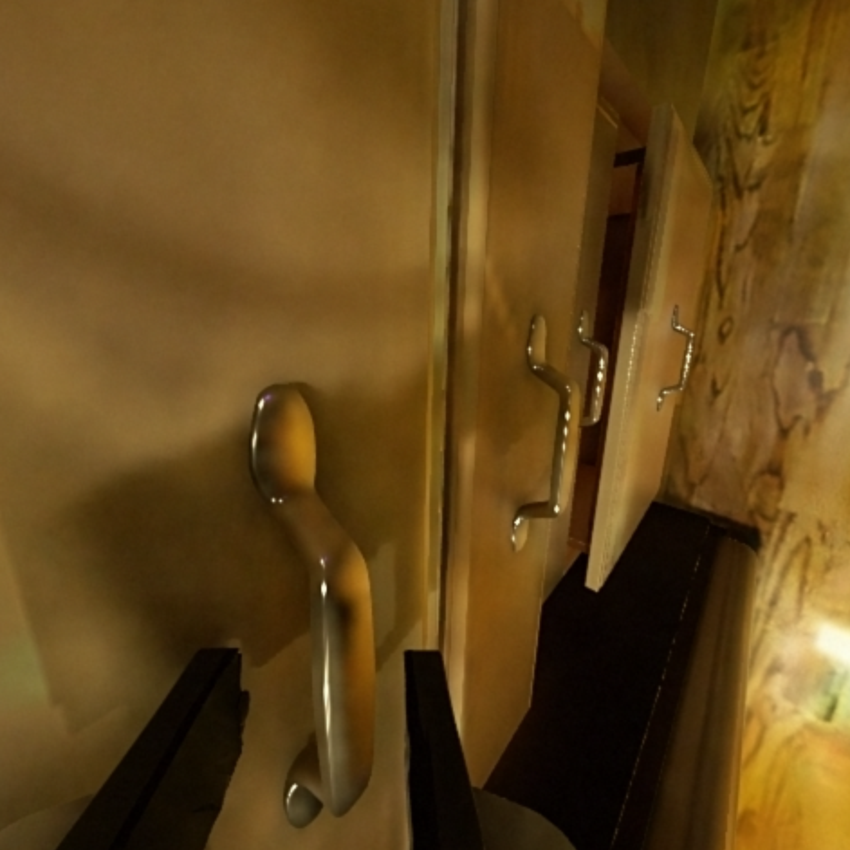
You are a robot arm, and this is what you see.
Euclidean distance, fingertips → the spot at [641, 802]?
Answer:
Something like 38.9 cm.
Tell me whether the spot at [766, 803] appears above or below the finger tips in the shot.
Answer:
The spot at [766, 803] appears below the finger tips in the shot.
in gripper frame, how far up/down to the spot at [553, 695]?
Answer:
Shift 23.9 cm down.
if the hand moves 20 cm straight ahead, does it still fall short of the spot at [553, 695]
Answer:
yes
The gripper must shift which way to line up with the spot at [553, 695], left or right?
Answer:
Pretty sure it's right.
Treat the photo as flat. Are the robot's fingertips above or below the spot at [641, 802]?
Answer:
In the photo, the robot's fingertips are above the spot at [641, 802].
